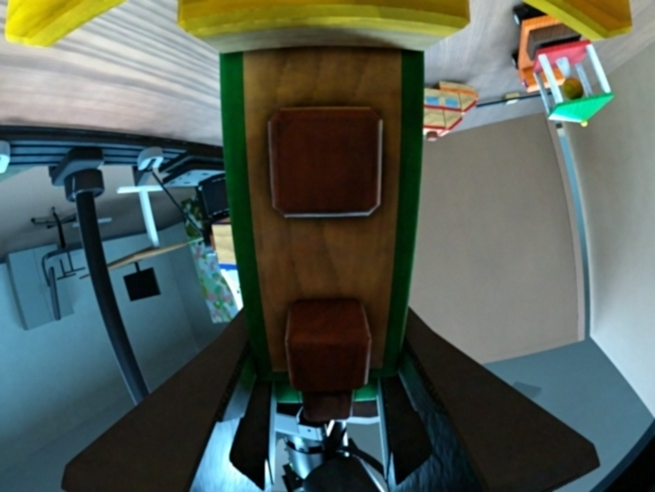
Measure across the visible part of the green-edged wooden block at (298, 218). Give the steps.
True size ≈ 3.1 cm
Endpoints: (229, 218), (418, 218)
Apparent size = 418 - 229 = 189 px
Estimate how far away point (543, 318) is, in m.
0.822
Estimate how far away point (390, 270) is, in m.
0.054
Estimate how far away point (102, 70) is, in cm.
17.1
